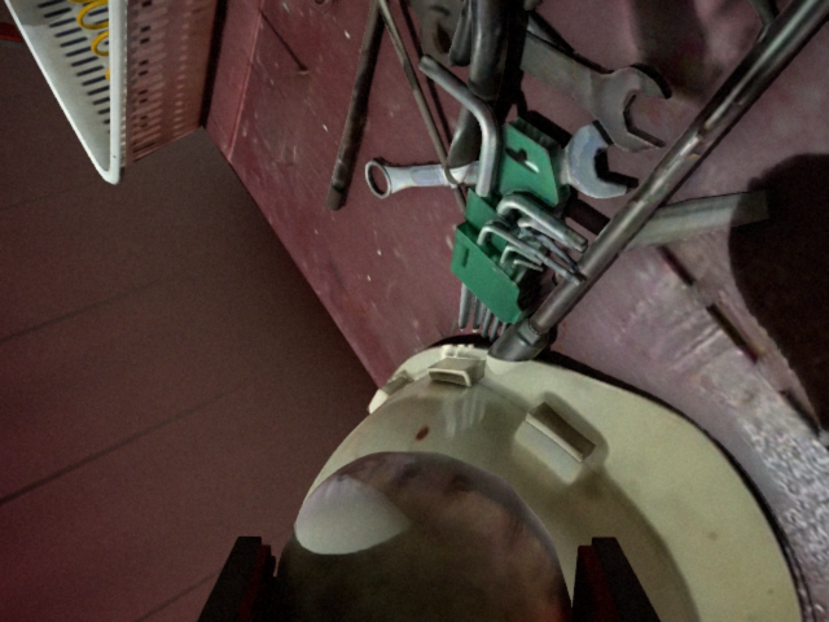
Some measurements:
Q1. What advance is still needed to bring the fingertips level with the silver combination wrench near (579, 152)? Reply in plain English.
A1. 6.3 inches in the pointing direction.

Q2. What forward distance along the gripper's pointing direction separates the fingertips from the wrench near (592, 93)? Reply in plain English.
A2. About 6.1 inches, forward only.

Q3. How much should the hand move up or down, in its own frame, to line up with the flat metal strip near (692, 223)? Reply in plain English.
A3. Looks like 1.7 inches up.

Q4. I need to line up with the flat metal strip near (692, 223). How far sideways? Reply in plain English.
A4. 3.8 inches to the right, roughly.

